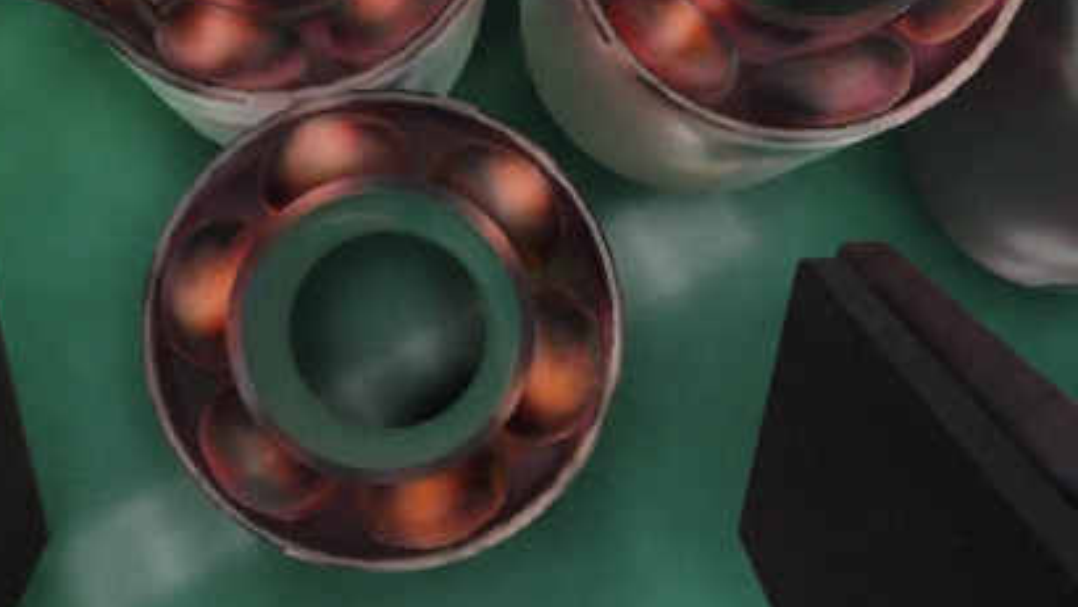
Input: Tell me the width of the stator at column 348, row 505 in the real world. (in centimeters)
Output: 4.5 centimeters
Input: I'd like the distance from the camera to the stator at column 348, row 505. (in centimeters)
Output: 9.4 centimeters
